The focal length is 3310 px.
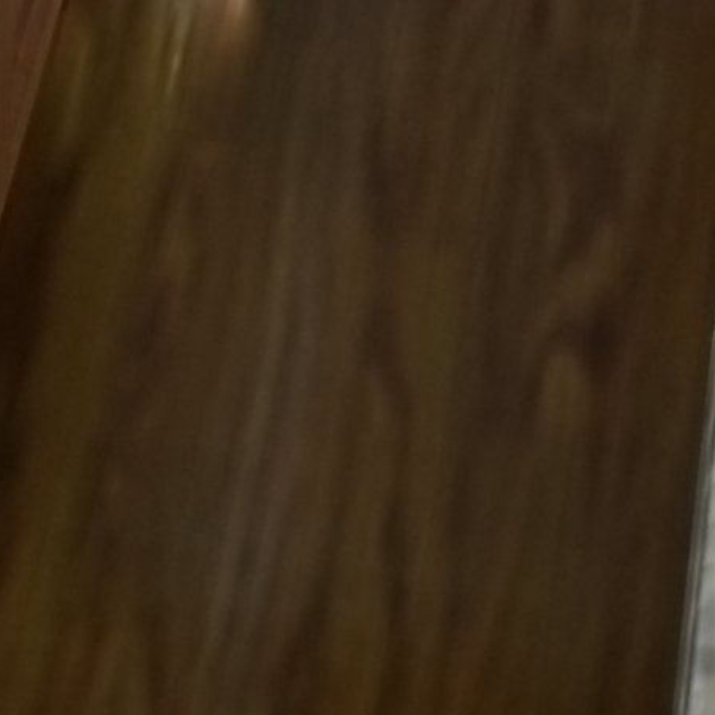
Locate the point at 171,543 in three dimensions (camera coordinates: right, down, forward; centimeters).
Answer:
(-8.4, 8.4, 150.4)

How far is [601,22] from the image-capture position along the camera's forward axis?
1738 mm

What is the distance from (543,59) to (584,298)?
159 mm

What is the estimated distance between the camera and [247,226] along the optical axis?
5.330 ft

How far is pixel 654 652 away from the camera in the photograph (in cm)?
149.8

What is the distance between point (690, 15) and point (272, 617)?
0.45 meters

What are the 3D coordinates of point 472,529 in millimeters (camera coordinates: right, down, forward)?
(53, 79, 1528)

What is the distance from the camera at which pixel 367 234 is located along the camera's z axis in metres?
1.63

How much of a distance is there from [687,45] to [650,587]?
346 millimetres

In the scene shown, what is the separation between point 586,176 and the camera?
1.67m

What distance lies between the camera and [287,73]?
1.69 metres

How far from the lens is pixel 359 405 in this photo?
1.56m

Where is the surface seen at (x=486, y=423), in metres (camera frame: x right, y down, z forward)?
(0.061, 0.031, 1.567)

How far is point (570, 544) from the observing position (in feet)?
5.02

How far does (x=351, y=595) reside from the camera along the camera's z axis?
1.50 metres
